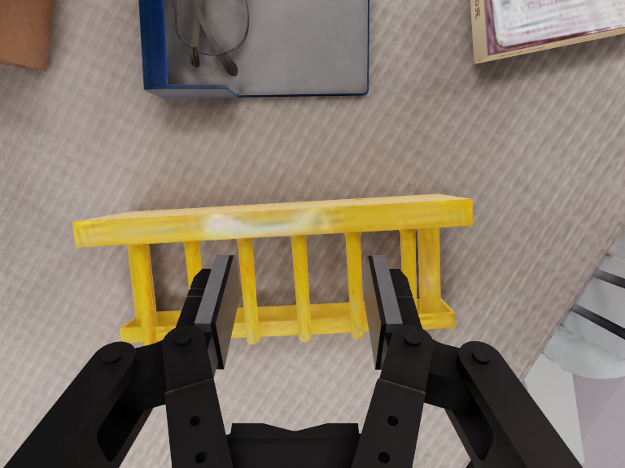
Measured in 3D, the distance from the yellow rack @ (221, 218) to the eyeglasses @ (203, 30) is 0.12 m.
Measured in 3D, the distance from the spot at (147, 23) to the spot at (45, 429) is 0.23 m.
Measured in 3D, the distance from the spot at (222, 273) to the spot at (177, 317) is 0.18 m.
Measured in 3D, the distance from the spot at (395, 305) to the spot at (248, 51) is 0.22 m.
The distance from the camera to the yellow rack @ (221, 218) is 0.23 m.
